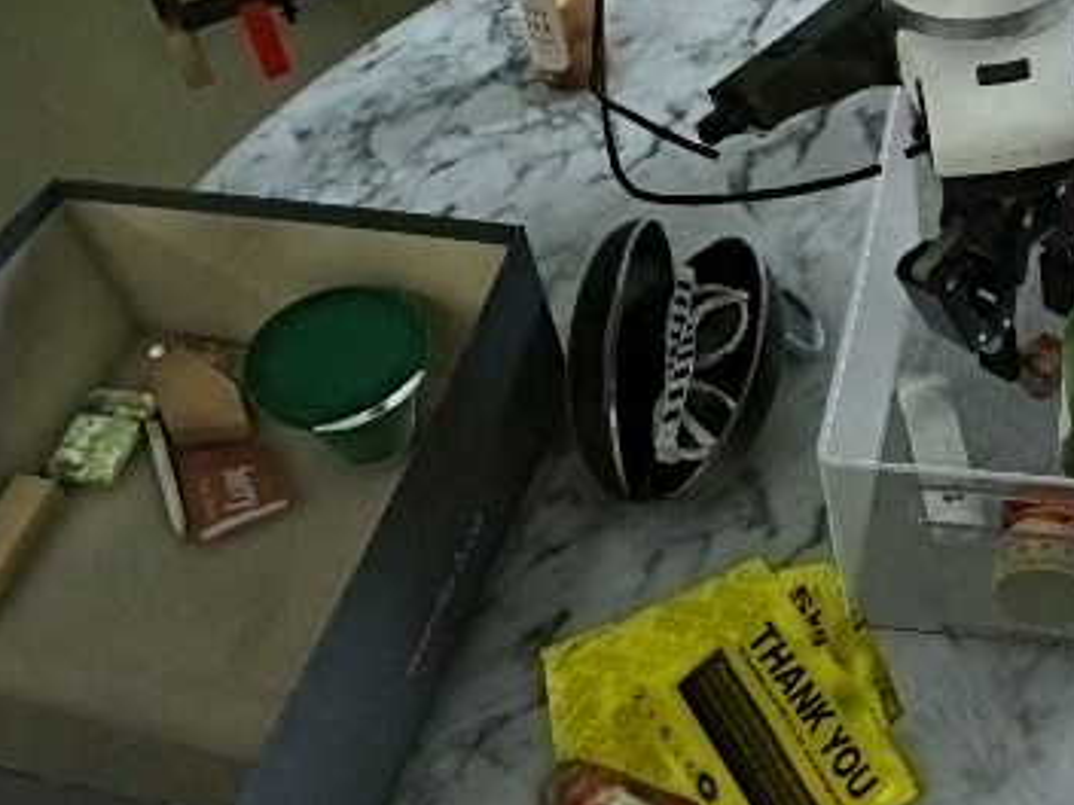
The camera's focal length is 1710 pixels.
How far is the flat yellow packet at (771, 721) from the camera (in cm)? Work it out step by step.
Physical span ≈ 11.8 cm
Opposite edges: (637, 779), (887, 672)
Apparent span = √((887 - 637)² + (779 - 672)²) = 272 px
Distance from the camera = focal length × physical span / apparent span = 1710 × 11.8 / 272 = 74.2 cm
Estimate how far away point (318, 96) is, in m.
1.095
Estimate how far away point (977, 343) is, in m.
0.789
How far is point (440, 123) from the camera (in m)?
1.060
